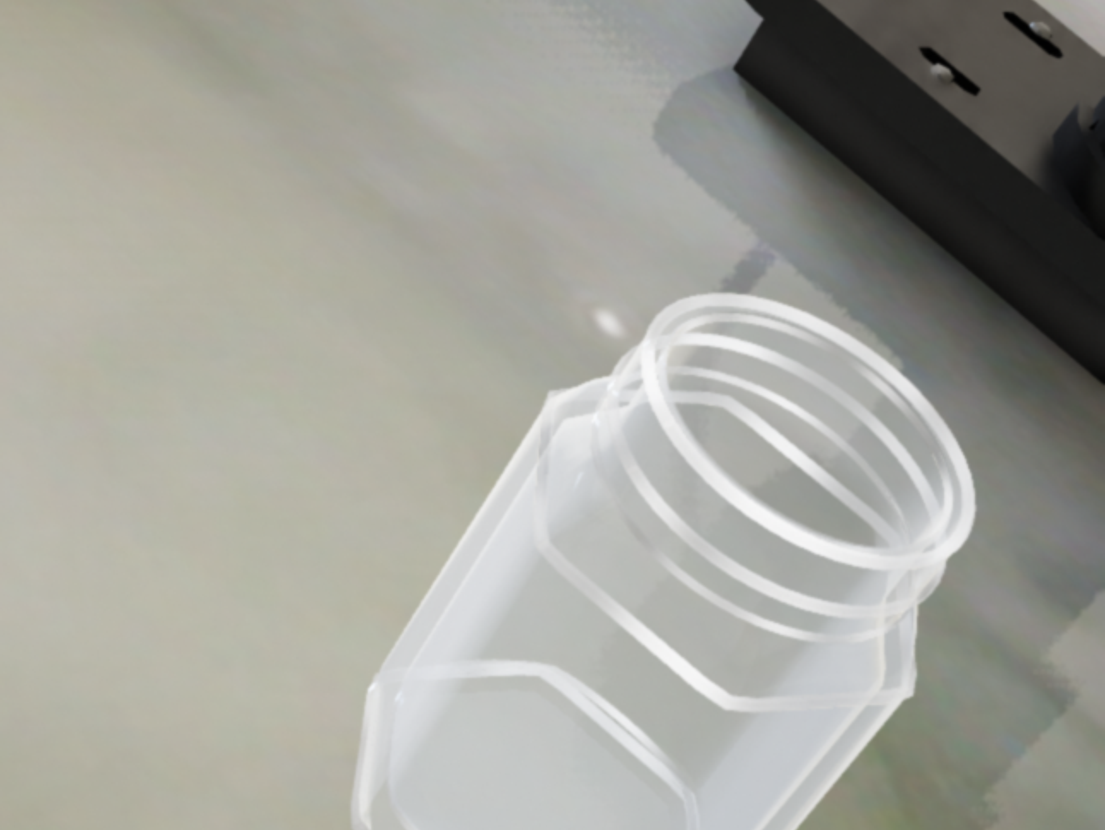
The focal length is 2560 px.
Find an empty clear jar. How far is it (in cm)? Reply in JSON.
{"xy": [686, 690], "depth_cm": 28.6}
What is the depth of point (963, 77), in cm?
50.5
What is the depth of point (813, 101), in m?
0.509
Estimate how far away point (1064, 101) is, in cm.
51.7
